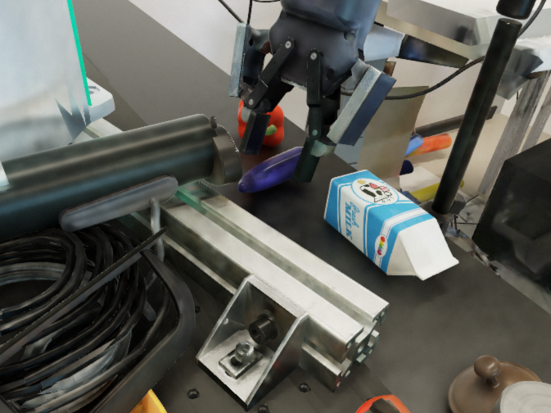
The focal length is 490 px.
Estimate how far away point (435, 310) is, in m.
0.332
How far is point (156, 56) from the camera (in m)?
0.678
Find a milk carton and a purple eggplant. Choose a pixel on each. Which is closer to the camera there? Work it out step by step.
Milk carton: pixel (403, 243), depth ≈ 33.0 cm
Purple eggplant: pixel (282, 165), depth ≈ 42.4 cm
Compare the depths: 33.0 < 42.4
Closer: milk carton
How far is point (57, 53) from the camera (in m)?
0.291
